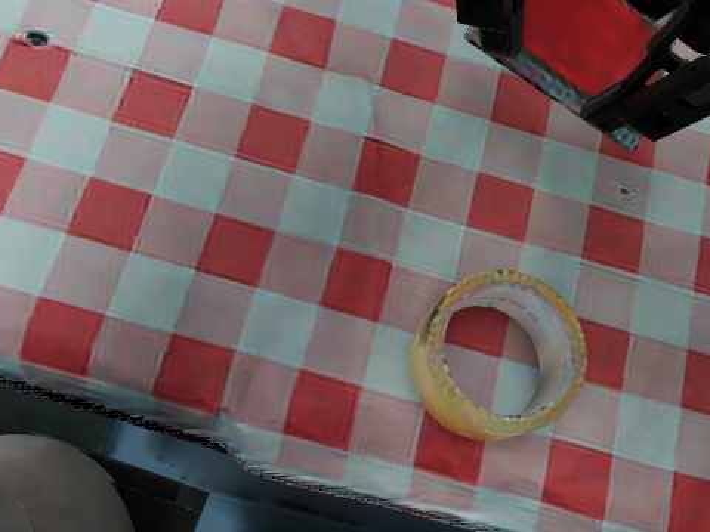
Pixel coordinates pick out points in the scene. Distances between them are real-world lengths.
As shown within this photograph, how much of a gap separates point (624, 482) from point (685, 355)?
0.095m

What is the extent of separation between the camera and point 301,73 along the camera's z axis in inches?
20.91

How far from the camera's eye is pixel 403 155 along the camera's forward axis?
523 mm

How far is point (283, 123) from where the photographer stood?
519mm

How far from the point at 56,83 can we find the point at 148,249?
128mm

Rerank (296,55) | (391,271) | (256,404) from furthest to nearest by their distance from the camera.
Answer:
(296,55), (391,271), (256,404)

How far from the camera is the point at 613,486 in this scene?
477mm

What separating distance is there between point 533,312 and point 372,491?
5.71 inches

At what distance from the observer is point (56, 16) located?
51.9 centimetres

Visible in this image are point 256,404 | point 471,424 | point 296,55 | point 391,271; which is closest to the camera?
point 471,424

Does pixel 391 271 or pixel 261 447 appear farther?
pixel 391 271

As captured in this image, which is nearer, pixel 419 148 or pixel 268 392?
pixel 268 392

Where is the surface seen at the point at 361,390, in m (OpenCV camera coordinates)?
(0.004, 0.076, 0.474)

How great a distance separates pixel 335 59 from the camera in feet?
1.763

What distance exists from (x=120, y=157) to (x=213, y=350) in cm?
13.9

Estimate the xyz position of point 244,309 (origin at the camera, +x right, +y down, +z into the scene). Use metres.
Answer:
(-0.068, 0.027, 0.479)

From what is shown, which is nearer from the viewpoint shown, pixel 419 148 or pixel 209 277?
pixel 209 277

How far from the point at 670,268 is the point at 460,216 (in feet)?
0.487

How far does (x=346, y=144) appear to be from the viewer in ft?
1.707

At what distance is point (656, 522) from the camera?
1.556ft

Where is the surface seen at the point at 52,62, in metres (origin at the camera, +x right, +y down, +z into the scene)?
(-0.197, -0.132, 0.509)

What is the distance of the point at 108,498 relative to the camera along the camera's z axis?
1.356 feet

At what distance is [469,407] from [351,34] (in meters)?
0.275
